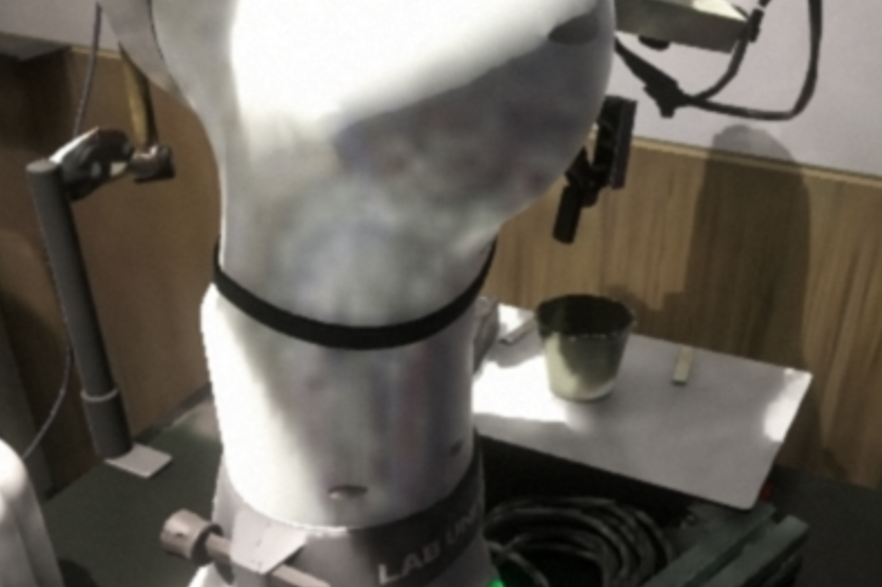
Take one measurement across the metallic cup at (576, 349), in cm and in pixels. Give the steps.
Physical span ≈ 5.7 cm
Opposite edges: (543, 349), (624, 349)
Span in the image = 624 - 543 = 81 px
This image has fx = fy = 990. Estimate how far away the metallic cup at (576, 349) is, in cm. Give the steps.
Distance from the camera = focal length · physical span / span in the image = 990 · 5.7 / 81 = 69.7 cm
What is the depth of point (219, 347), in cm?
37.5
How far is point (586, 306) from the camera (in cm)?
74.2
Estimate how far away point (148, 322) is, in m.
1.518
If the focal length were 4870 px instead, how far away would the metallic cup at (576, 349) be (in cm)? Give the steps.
Distance from the camera = focal length · physical span / span in the image = 4870 · 5.7 / 81 = 342.7 cm
